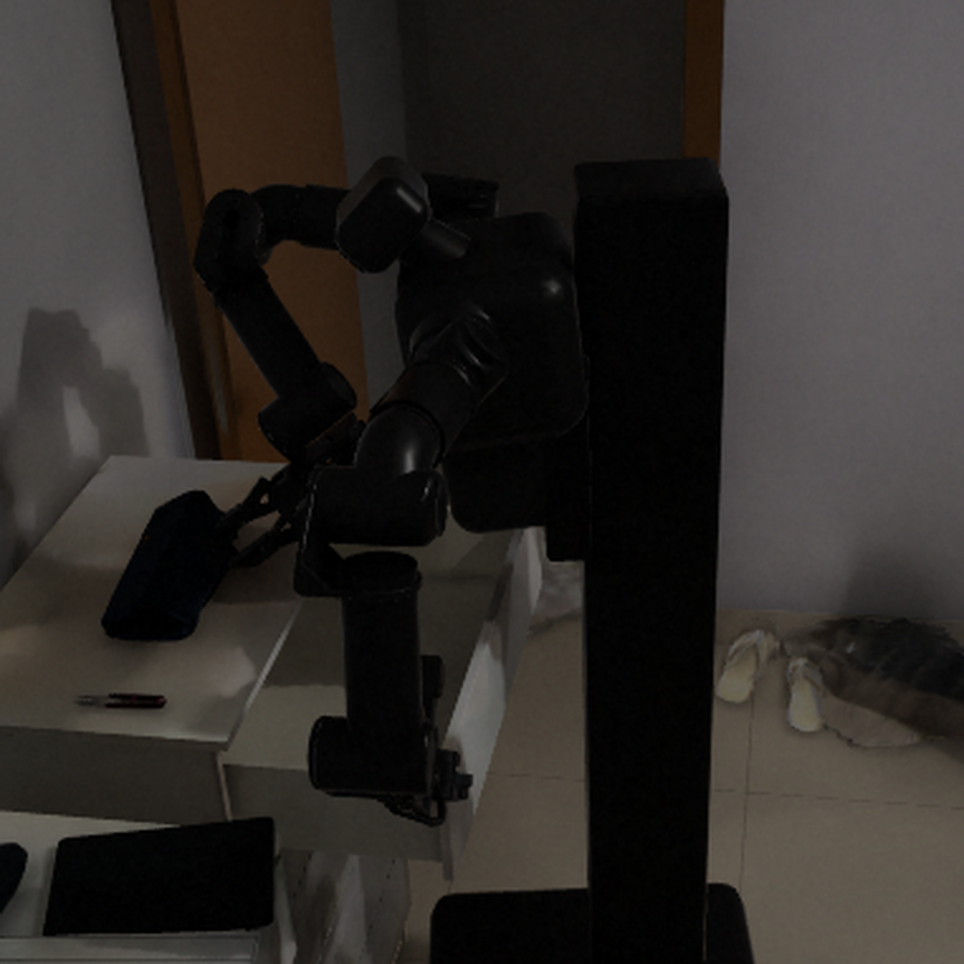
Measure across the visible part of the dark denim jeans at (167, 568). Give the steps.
True span: about 13.6 cm
Opposite edges: (134, 552), (215, 593)
Span in the image = sqrt((215 - 134)^2 + (593 - 552)^2) = 91 px
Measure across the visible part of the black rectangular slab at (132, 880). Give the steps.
True span: about 25.5 cm
Opposite edges: (50, 885), (275, 872)
Span in the image = sqrt((275 - 50)^2 + (885 - 872)^2) = 225 px
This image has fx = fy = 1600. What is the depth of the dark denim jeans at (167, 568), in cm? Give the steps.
Depth = focal length * true span / span in the image = 1600 * 13.6 / 91 = 239.1 cm
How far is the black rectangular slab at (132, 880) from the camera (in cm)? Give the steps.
Depth = focal length * true span / span in the image = 1600 * 25.5 / 225 = 181.3 cm
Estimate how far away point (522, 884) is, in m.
3.254
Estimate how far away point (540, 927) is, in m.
2.831
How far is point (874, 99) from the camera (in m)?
3.193
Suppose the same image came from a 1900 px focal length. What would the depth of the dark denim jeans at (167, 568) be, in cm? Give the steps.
Depth = focal length * true span / span in the image = 1900 * 13.6 / 91 = 284.0 cm
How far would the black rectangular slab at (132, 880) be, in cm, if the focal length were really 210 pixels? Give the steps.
Depth = focal length * true span / span in the image = 210 * 25.5 / 225 = 23.8 cm
